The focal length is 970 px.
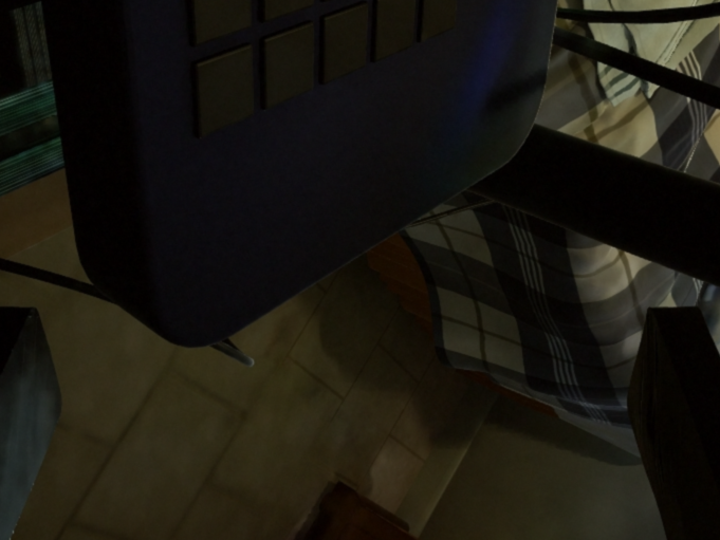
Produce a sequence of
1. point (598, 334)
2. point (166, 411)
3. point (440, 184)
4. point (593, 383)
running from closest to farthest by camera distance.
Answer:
1. point (440, 184)
2. point (598, 334)
3. point (593, 383)
4. point (166, 411)

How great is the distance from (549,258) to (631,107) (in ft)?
1.028

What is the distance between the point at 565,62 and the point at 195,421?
1.117 metres

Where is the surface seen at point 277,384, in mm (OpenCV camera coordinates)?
(-170, 235, 2008)

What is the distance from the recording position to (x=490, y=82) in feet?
0.932

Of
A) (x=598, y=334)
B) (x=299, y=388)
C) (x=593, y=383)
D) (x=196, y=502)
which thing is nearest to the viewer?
(x=598, y=334)

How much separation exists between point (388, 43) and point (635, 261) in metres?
1.203

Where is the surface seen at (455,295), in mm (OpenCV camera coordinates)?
(165, 44, 1679)

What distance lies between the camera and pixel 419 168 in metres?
0.270

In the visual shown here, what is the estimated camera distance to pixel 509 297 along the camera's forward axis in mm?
1545

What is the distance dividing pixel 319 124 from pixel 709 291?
1.633 meters

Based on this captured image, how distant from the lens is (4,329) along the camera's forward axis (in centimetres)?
13.0

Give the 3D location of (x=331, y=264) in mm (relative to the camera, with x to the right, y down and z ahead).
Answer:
(-7, -1, 252)

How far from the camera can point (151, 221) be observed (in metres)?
0.193

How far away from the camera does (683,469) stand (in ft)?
0.393

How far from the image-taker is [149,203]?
19.1 centimetres

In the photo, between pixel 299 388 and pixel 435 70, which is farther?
pixel 299 388

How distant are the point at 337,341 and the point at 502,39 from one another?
187.1 centimetres

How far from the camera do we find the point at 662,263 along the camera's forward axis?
1.057ft

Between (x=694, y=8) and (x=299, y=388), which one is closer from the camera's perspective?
(x=694, y=8)

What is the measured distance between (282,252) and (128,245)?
0.046 metres

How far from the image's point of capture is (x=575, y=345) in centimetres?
155.0

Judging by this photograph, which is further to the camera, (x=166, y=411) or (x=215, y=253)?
(x=166, y=411)
